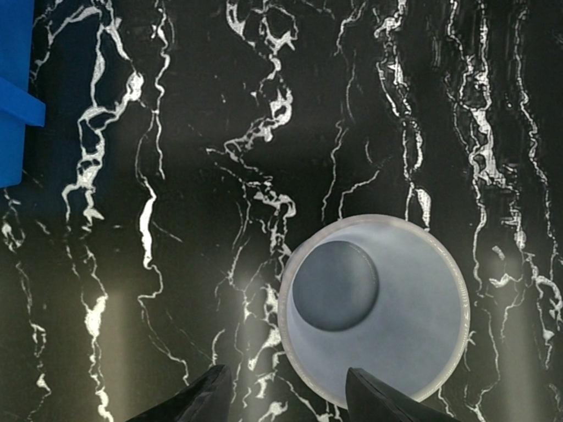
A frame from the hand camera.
camera-to-pale grey mug at x=398, y=281 distance: 20 cm.
the spot at pixel x=40, y=145 camera distance: 24 cm.
the spot at pixel x=362, y=260 camera depth: 24 cm.
measured depth of the spot at pixel x=111, y=217: 24 cm.
the spot at pixel x=386, y=202 depth value: 25 cm.
